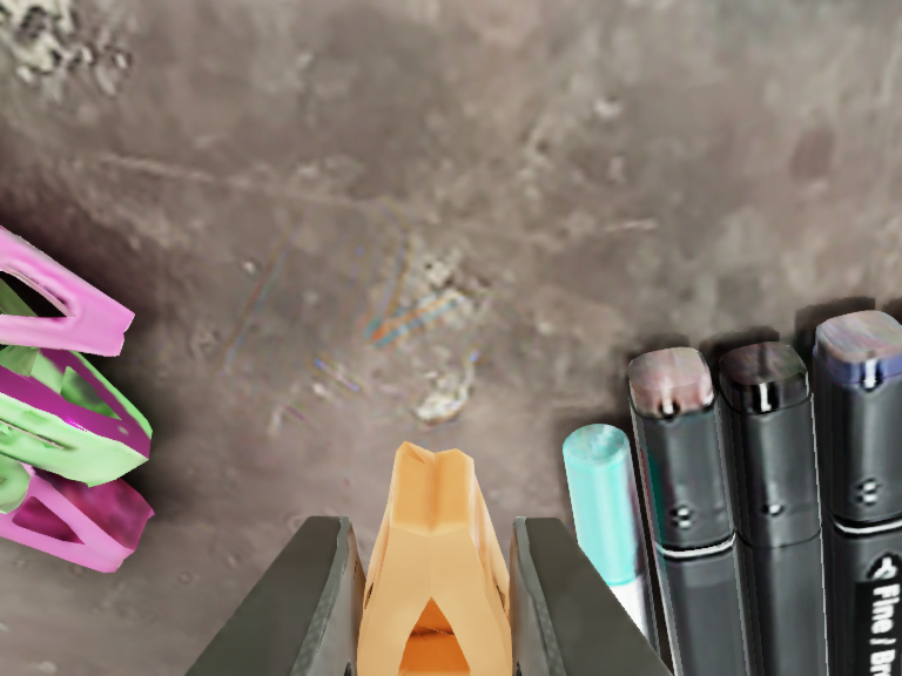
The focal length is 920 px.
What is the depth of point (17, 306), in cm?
15.4
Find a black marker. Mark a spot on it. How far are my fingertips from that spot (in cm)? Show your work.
Where the fingertips would meet: pixel (435, 562), depth ≈ 10.0 cm
Black marker: pixel (684, 462), depth ≈ 15.9 cm
Ahead = object depth - fingertip depth = 15.9 - 10.0 = 5.9 cm
Right of the fingertips ≈ 4.2 cm
Down from the fingertips ≈ -0.3 cm
Distance = sqrt(ahead^2 + right^2 + down^2) = sqrt(5.9^2 + 4.2^2 + (-0.3)^2) = 7.2 cm
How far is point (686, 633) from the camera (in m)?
0.181
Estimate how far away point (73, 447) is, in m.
0.157
